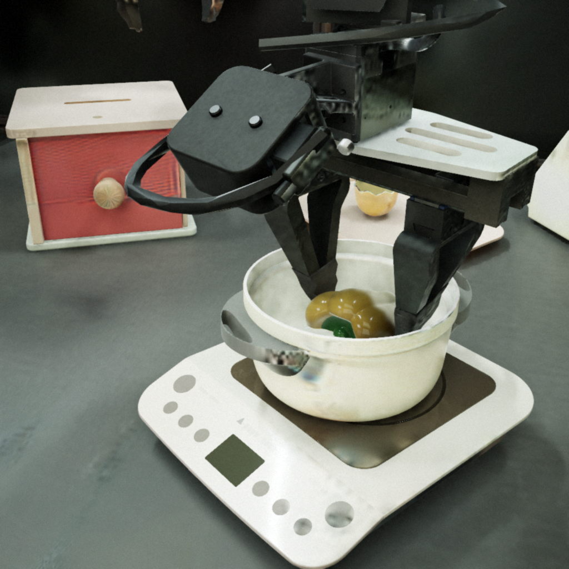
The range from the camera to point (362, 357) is 13.5 in.
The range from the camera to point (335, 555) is 12.2 in.
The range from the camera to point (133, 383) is 18.3 in.
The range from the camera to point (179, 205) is 9.9 in.
